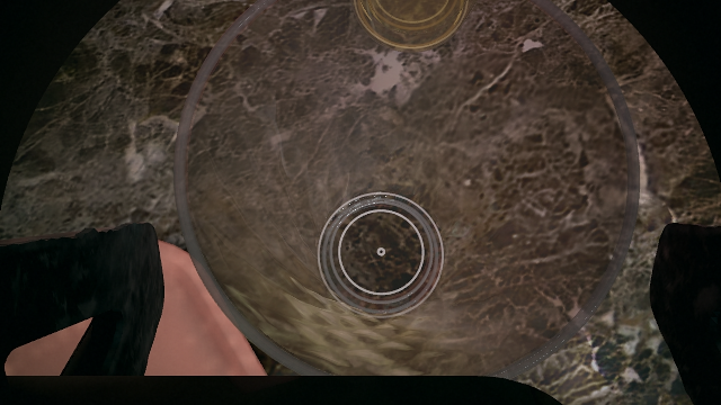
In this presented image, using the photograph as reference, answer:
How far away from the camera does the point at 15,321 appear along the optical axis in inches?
2.53

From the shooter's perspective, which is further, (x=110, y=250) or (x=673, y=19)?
(x=110, y=250)

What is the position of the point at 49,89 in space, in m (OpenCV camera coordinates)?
(-0.137, -0.050, 0.260)

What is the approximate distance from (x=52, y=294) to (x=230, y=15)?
8.66 inches

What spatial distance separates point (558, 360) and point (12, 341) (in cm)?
21.3

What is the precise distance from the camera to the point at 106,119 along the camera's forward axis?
25.8 cm

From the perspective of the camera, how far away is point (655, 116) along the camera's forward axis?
258 millimetres

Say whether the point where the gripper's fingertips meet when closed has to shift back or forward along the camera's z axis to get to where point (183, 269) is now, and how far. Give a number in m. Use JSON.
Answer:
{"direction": "forward", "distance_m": 0.123}

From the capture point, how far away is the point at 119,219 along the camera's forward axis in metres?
0.248

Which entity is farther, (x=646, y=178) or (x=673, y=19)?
(x=646, y=178)

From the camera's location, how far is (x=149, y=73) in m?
0.262

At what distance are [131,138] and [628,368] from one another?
227 millimetres

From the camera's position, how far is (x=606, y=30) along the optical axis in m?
0.266

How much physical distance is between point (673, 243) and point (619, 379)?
0.156 m

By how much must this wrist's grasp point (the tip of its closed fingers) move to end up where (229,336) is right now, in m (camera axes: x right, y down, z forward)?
(-0.058, 0.041, 0.117)

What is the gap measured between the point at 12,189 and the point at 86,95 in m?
0.050

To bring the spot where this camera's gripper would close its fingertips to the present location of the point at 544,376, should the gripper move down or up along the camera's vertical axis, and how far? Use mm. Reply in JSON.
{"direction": "down", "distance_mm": 59}

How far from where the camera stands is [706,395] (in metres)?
0.092

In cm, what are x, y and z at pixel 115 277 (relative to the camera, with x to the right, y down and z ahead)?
(-3.6, 1.1, 8.8)

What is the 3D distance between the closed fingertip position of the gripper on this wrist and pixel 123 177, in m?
0.182

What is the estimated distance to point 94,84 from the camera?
0.856 feet

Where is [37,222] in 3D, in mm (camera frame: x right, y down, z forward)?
(-135, 8, 248)

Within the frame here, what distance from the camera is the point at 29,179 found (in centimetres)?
25.2

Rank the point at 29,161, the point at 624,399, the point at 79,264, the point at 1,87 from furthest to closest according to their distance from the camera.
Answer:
the point at 29,161
the point at 624,399
the point at 79,264
the point at 1,87

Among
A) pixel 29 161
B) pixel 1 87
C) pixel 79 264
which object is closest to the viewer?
pixel 1 87

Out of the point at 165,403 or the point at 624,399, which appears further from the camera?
the point at 624,399
